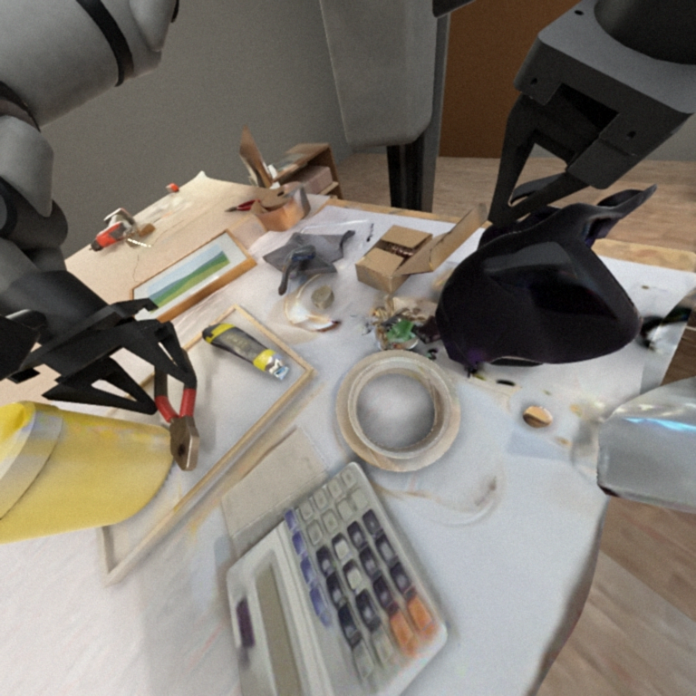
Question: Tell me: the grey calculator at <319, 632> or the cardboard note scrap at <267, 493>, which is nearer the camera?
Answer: the grey calculator

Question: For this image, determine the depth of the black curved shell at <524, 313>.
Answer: 6.3 inches

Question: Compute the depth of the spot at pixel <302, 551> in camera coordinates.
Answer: 6.2 inches

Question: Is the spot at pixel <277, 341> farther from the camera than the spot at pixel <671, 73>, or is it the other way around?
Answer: the spot at pixel <277, 341>

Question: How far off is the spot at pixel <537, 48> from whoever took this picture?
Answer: 3.3 inches

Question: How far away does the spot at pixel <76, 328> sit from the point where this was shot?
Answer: 6.8 inches

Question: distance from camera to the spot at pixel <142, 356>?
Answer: 7.8 inches

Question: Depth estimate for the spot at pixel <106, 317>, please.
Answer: 7.1 inches

